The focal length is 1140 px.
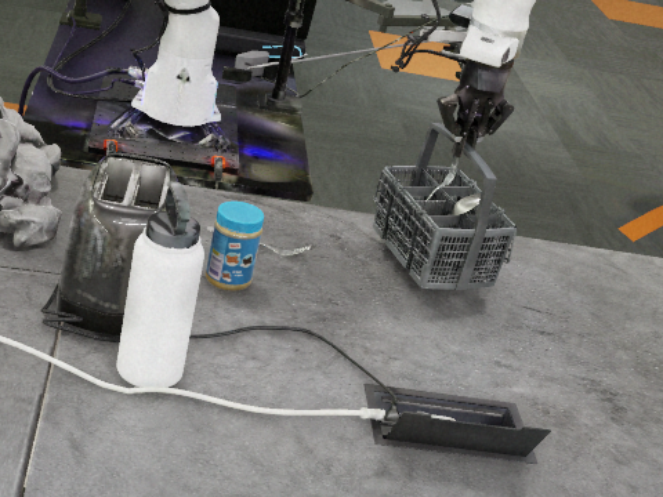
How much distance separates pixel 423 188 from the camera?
1949mm

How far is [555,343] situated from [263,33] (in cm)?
134.8

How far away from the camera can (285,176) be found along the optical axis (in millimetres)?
2325

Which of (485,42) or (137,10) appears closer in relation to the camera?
(485,42)

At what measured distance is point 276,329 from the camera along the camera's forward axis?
1.71 metres

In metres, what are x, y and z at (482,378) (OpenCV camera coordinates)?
(0.227, 0.196, 1.720)

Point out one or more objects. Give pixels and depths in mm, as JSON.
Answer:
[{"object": "white water bottle", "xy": [155, 279], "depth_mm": 1434}, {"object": "utensil holder", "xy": [412, 220], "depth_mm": 1875}, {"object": "black toaster cord", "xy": [392, 417], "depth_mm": 1591}, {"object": "white power cord", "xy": [362, 413], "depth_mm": 1525}, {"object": "peanut butter jar", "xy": [238, 275], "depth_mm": 1768}]

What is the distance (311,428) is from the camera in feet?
4.99

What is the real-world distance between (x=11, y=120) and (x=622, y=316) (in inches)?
43.09

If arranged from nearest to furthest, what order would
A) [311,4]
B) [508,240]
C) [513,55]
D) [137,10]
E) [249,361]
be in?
1. [249,361]
2. [513,55]
3. [508,240]
4. [311,4]
5. [137,10]

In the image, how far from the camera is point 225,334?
1.66 meters

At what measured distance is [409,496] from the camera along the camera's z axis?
1.44m

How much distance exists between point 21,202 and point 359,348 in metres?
0.58

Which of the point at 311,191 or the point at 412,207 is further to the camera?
the point at 311,191

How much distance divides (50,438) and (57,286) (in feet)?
1.14

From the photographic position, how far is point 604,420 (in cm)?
169.3

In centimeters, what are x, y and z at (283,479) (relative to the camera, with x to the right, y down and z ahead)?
(-5.9, 28.8, 141.8)

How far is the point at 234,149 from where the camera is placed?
7.725 feet
